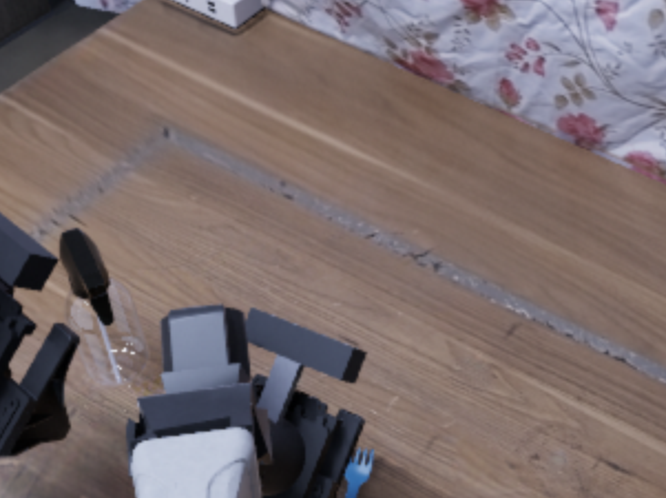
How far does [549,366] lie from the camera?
3.154ft

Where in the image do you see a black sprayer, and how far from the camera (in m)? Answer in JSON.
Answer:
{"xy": [96, 282], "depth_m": 0.821}

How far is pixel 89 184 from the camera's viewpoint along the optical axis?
1.159 m

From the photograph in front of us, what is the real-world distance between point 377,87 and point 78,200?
0.390m

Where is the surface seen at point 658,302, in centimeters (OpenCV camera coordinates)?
(34.5, 5.7, 100.9)

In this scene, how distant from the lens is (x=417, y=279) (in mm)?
1044

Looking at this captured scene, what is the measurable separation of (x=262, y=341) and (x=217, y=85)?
61.4 cm

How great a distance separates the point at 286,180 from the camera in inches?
45.38

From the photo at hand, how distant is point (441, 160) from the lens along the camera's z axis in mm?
1166

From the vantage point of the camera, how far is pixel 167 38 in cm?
133.9

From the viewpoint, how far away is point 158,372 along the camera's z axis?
0.981 meters

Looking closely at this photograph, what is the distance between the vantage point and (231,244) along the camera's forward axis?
1089 mm

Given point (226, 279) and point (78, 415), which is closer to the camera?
point (78, 415)

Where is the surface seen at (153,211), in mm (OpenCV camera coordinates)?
(-197, -42, 1127)

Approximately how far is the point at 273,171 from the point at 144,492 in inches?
26.73

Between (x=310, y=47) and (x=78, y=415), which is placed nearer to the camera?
(x=78, y=415)

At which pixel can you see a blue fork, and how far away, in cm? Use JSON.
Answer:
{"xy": [355, 474], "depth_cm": 89.1}

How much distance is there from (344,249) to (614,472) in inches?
14.88

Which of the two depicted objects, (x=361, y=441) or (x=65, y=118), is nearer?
(x=361, y=441)
